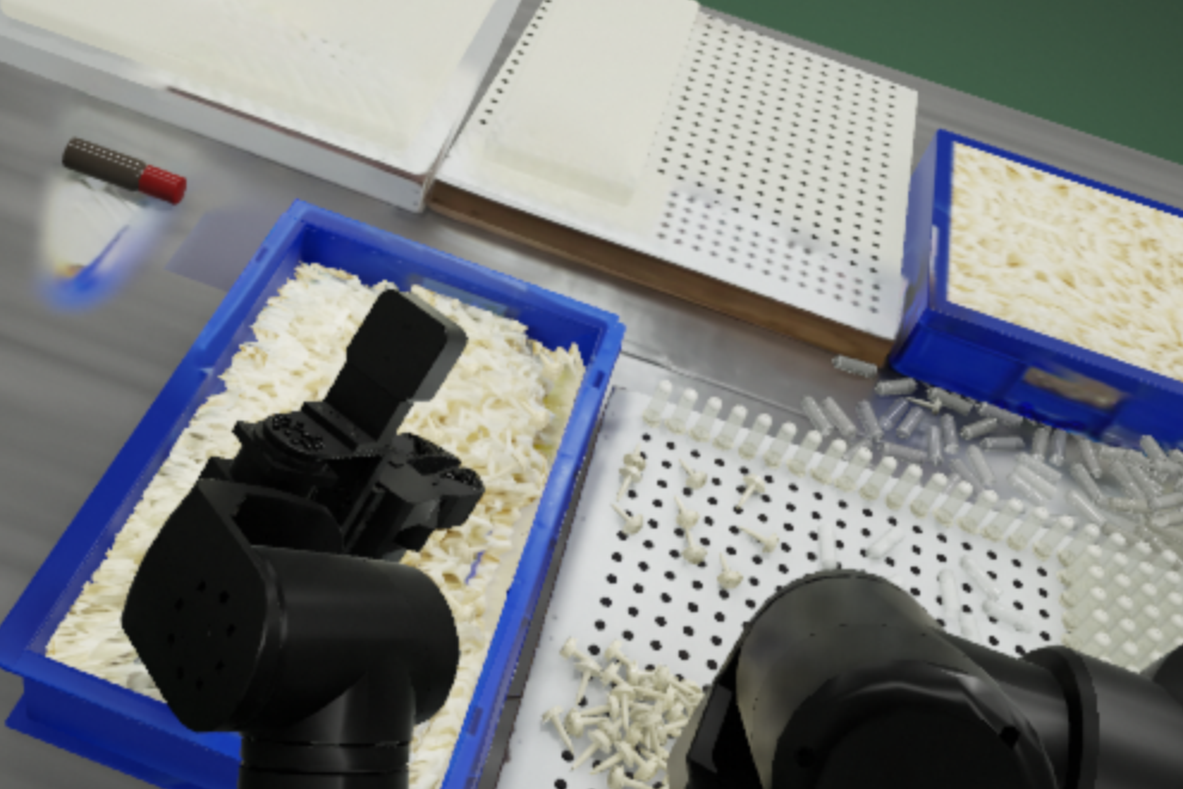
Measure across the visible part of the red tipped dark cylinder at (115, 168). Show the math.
Actual size: about 13.6 cm
Endpoints: (64, 150), (183, 192)
Size in the image = sqrt((183 - 64)^2 + (192 - 150)^2) = 126 px
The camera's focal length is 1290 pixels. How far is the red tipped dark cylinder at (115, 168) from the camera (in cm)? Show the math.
Depth = focal length * actual size / size in the image = 1290 * 13.6 / 126 = 139.2 cm
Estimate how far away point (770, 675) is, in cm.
45.3
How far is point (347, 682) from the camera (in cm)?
54.1
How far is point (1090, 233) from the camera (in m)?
1.52
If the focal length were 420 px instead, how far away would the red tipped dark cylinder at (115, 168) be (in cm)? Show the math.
Depth = focal length * actual size / size in the image = 420 * 13.6 / 126 = 45.3 cm
